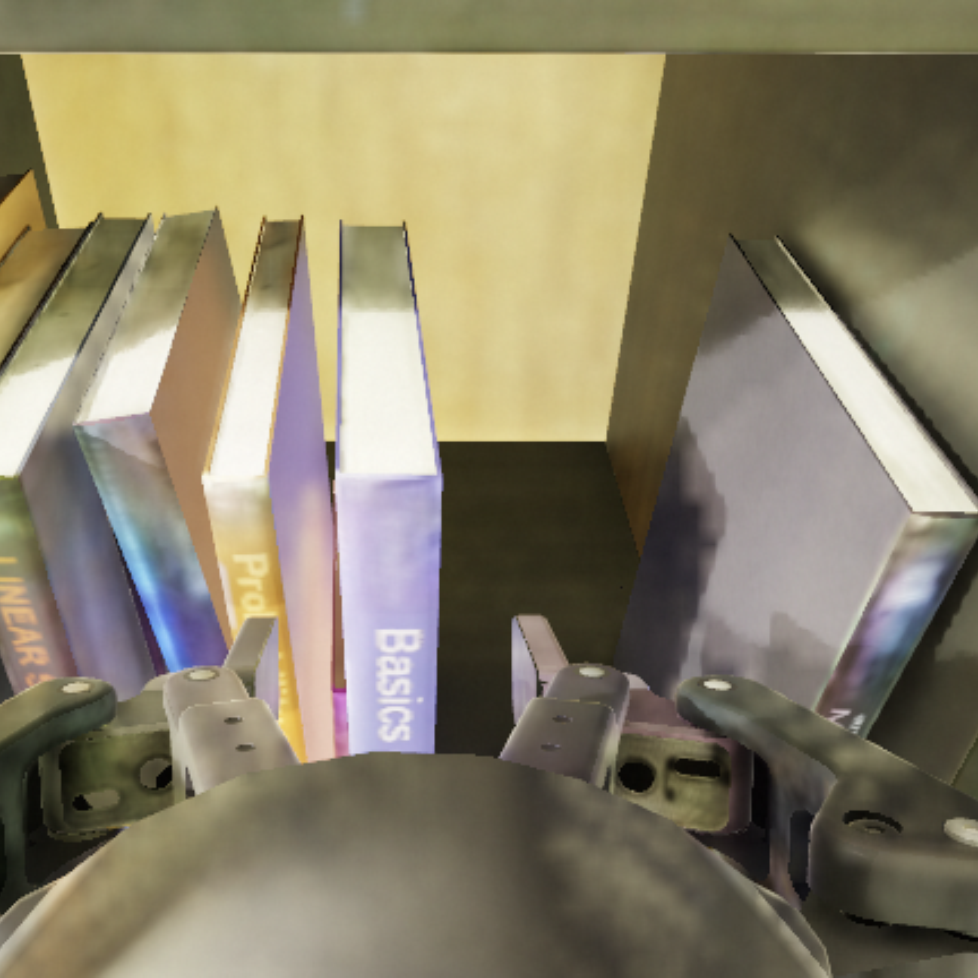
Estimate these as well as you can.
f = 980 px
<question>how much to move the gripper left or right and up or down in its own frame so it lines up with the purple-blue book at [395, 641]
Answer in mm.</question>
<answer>1 mm to the left and 12 mm down</answer>
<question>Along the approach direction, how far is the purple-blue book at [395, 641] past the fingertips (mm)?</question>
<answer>49 mm</answer>
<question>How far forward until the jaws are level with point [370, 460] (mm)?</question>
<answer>33 mm</answer>
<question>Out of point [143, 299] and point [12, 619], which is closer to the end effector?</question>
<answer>Point [12, 619]</answer>
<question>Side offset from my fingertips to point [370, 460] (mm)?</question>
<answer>6 mm to the left</answer>
